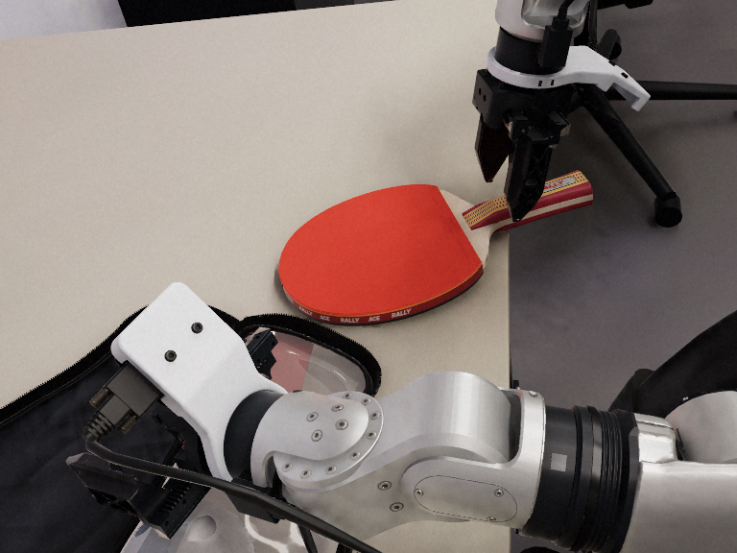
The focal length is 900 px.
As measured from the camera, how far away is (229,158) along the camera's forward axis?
0.862 metres

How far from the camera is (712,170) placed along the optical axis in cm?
196.2

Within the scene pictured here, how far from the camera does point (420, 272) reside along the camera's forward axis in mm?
669

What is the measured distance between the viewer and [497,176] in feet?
2.532

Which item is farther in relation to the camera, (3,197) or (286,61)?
(286,61)

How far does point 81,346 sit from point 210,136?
0.948 ft

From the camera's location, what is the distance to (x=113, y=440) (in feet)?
1.983

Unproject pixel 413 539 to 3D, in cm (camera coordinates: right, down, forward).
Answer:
(2.6, 15.2, 52.1)

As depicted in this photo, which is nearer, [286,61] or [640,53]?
[286,61]

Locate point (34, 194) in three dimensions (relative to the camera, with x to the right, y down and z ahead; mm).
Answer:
(-325, -80, 872)

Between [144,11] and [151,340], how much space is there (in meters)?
1.580

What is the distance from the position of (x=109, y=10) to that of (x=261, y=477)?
160.3 centimetres

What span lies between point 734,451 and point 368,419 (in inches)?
6.05

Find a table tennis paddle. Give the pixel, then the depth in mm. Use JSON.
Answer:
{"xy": [355, 280], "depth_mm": 676}

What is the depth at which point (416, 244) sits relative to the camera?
694 mm

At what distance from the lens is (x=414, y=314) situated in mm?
653

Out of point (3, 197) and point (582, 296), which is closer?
point (3, 197)

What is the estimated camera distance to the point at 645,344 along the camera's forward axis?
5.318 ft
